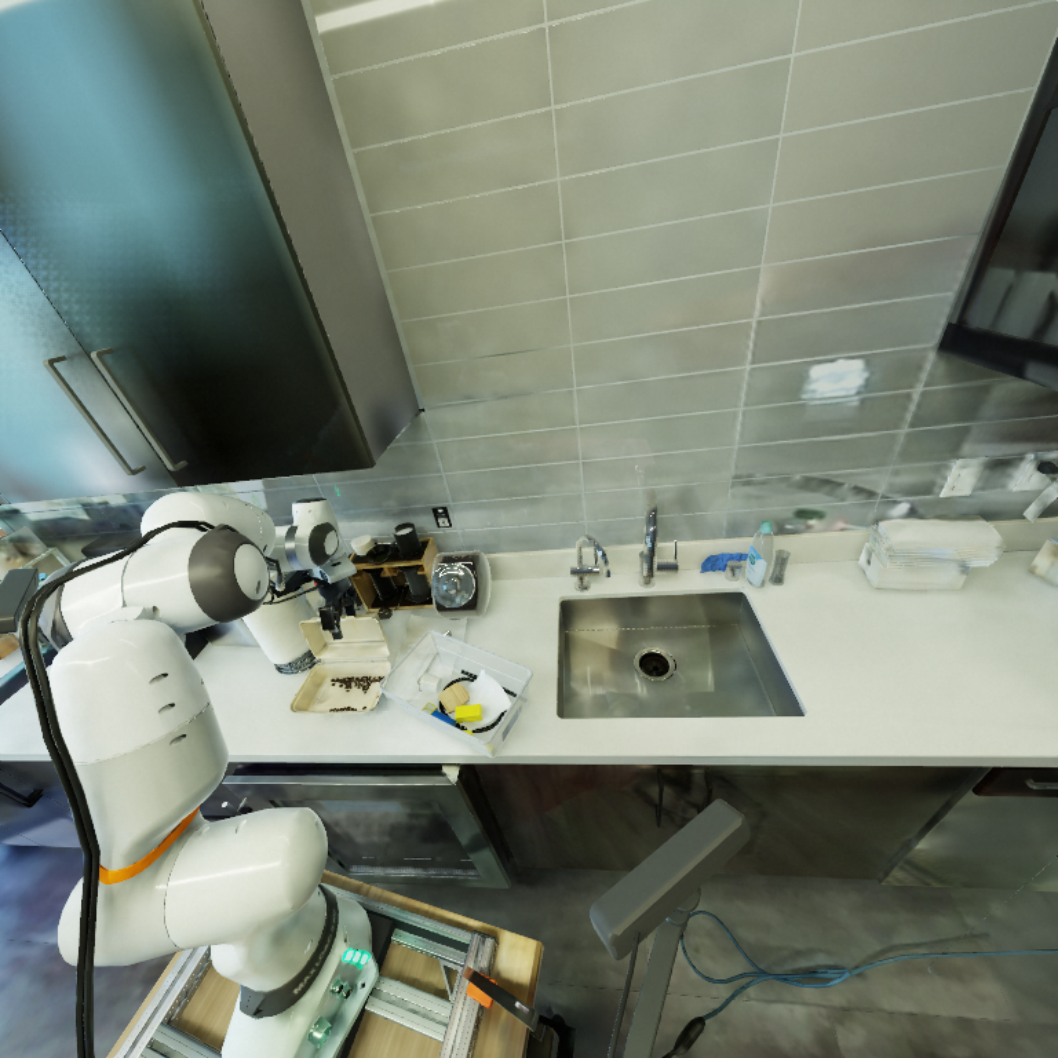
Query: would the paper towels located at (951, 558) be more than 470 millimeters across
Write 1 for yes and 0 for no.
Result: 0
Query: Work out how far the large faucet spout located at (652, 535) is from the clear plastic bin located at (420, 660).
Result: Approx. 673 millimeters.
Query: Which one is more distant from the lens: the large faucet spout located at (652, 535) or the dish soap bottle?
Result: The dish soap bottle.
